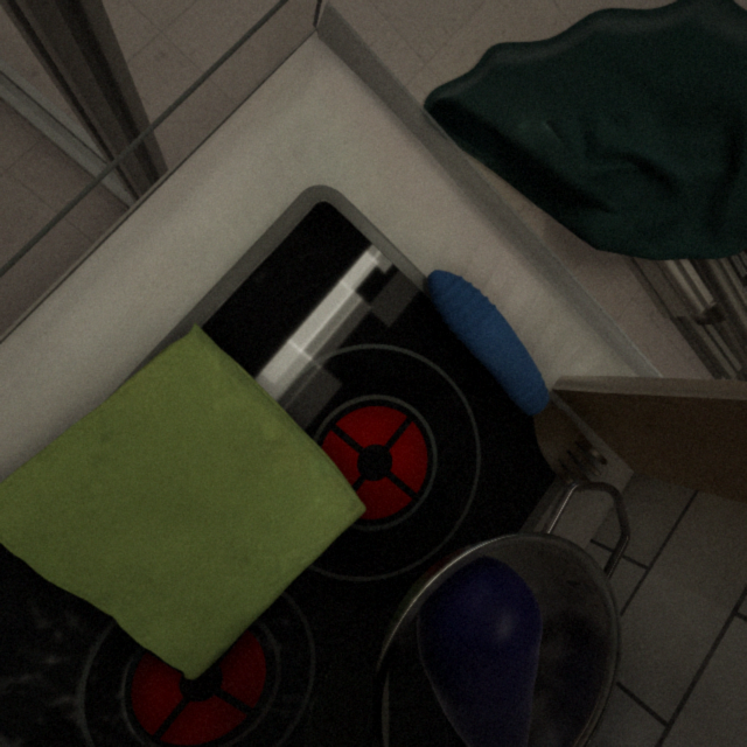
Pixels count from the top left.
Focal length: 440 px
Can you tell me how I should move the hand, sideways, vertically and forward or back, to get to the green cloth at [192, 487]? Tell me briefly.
Estimate: 7.0 centimeters left, 5.5 centimeters up and 2.4 centimeters forward.
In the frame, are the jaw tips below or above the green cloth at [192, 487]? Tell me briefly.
In the frame, the jaw tips are below the green cloth at [192, 487].
